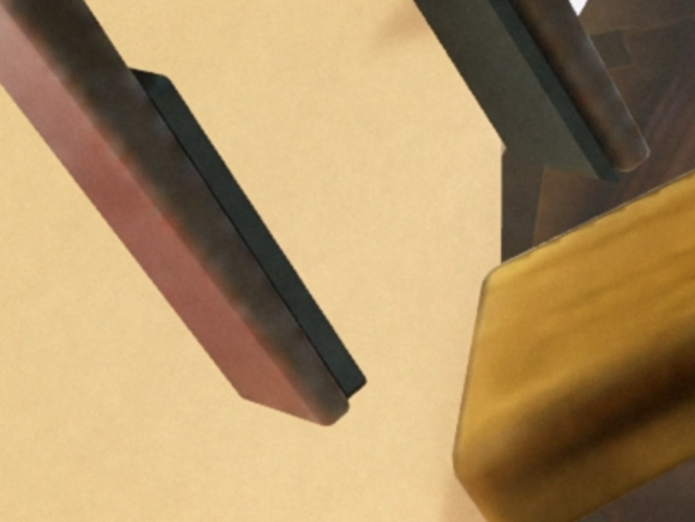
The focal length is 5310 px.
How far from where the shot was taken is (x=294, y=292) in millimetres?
575

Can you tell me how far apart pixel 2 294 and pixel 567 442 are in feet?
0.473

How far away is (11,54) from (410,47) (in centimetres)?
25.5

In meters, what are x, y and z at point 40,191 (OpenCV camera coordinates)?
(-0.049, -0.011, 0.839)

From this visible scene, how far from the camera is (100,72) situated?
0.560m

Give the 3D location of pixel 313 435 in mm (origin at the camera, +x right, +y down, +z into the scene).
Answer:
(-5, 25, 758)

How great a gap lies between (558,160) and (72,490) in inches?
7.73

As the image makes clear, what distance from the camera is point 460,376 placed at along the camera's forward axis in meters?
0.751

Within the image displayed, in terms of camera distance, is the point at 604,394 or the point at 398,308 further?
the point at 398,308

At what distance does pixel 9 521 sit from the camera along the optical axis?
78.0 centimetres

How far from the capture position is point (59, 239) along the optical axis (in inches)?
32.54

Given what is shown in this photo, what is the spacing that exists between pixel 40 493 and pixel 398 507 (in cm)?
6.8

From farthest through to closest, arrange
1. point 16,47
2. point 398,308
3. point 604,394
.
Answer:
point 398,308 > point 604,394 > point 16,47

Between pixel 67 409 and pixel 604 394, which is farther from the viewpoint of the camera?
pixel 67 409

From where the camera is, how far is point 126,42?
0.858m

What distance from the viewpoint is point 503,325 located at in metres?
0.724

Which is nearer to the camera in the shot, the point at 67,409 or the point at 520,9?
the point at 520,9

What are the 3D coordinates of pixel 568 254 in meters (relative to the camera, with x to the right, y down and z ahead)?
(0.030, -0.001, 0.728)

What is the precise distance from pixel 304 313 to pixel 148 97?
0.100 ft

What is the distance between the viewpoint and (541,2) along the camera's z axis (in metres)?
0.583

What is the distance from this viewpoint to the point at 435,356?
0.758 m

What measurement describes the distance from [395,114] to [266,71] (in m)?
0.033

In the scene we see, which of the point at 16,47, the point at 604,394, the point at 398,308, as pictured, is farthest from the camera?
the point at 398,308
